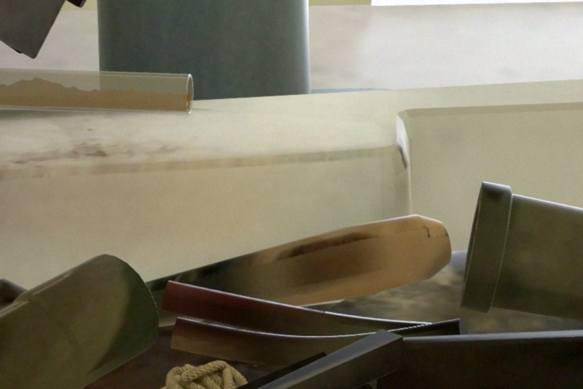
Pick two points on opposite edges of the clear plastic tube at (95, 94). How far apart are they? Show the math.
True size ≈ 1.9 cm
Opposite edges: (95, 112), (97, 71)
Size in pixels = √((97 - 95)² + (112 - 71)²) = 41 px
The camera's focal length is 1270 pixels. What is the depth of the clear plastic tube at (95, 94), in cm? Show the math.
Distance from the camera = focal length · true size / size in pixels = 1270 · 1.9 / 41 = 58.9 cm
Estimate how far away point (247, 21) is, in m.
0.976
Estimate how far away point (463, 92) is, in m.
0.638
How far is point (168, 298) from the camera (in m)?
0.519
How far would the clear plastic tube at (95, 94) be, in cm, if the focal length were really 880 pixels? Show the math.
Distance from the camera = focal length · true size / size in pixels = 880 · 1.9 / 41 = 40.8 cm
